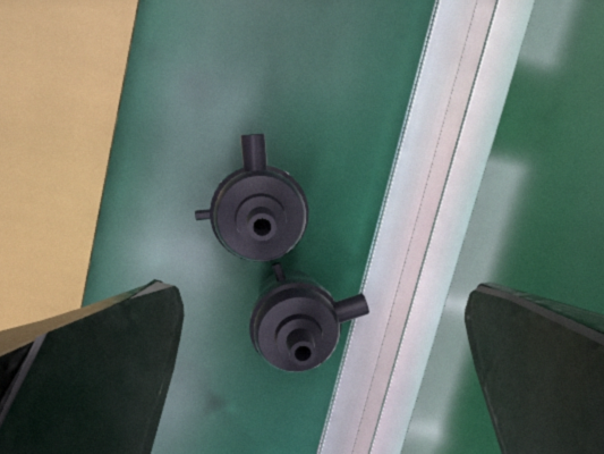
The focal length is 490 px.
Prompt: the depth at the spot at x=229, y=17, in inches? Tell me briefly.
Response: The camera sees the spot at x=229, y=17 at a depth of 7.4 inches.

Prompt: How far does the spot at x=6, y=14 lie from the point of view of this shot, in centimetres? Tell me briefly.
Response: From the lens, the spot at x=6, y=14 is about 17.6 centimetres away.

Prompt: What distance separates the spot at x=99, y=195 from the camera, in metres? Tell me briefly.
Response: From the lens, the spot at x=99, y=195 is about 0.193 metres away.

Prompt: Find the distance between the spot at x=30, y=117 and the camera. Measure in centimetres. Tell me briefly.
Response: The range from the camera to the spot at x=30, y=117 is 18.4 centimetres.

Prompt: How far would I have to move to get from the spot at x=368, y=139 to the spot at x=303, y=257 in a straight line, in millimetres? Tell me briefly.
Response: distance from the spot at x=368, y=139 to the spot at x=303, y=257 is roughly 58 millimetres

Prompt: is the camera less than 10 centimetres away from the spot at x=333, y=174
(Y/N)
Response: N

